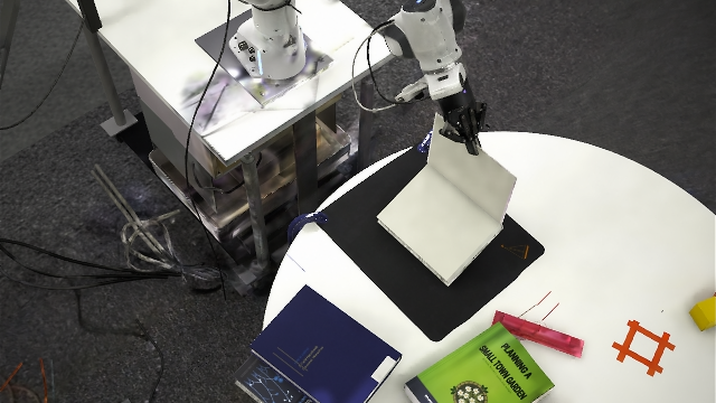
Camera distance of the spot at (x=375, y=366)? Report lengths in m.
1.59
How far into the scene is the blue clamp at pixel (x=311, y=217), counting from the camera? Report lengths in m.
1.84
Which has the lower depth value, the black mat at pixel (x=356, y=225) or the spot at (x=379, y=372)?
spot at (x=379, y=372)
